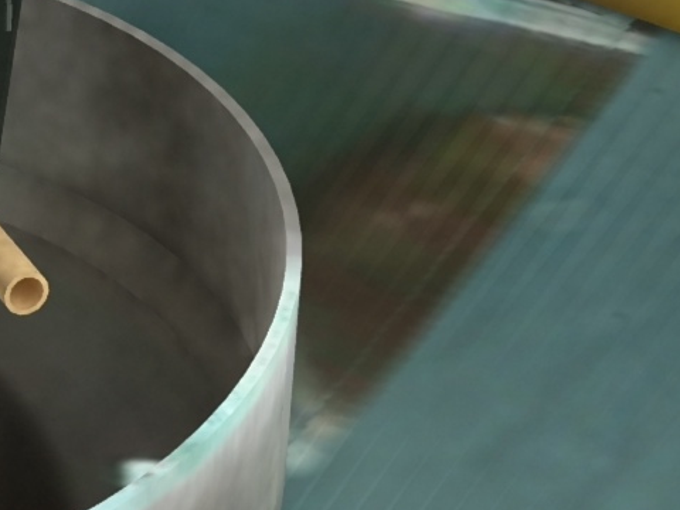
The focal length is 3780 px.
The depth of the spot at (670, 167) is 46.4 cm.
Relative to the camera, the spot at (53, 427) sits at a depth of 40.8 cm.
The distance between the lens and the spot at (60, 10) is 43.0 cm.
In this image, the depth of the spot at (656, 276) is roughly 44.3 cm.
